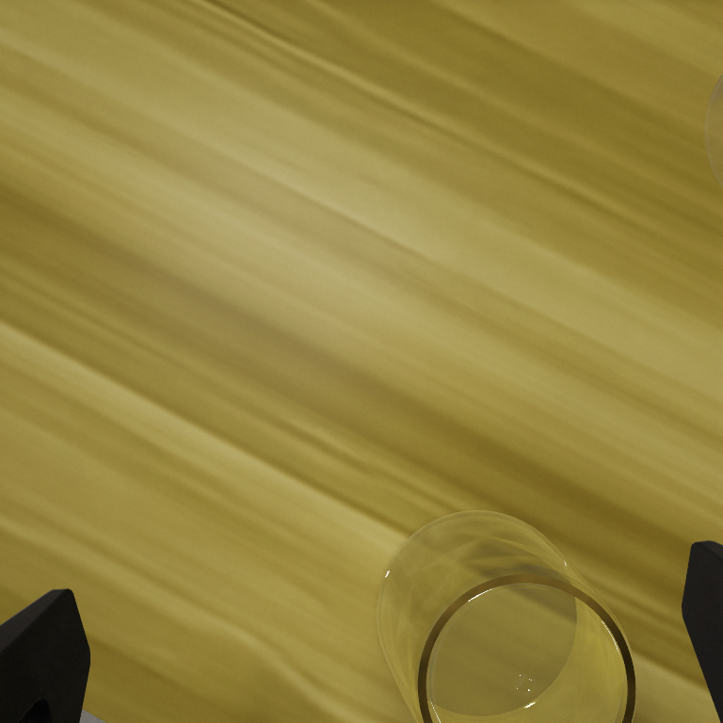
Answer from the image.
**What depth would a depth sensor at the camera report for the spot at pixel (311, 459)? A rough figure will do.**
0.27 m

**Estimate the camera's range to the spot at pixel (162, 373). A rough figure will do.**
0.27 m

**Checking: how far is the spot at pixel (125, 257) from the spot at pixel (419, 179)? A rough figure will do.**
0.11 m

**Depth of the spot at pixel (684, 394) from the viewer? A rough figure will do.**
0.27 m

**Tell me the distance between the camera and the spot at pixel (419, 179). A rough figure will do.**
0.28 m

**What's the distance to the spot at pixel (623, 167) from the camera position? A rough figure will do.**
0.28 m

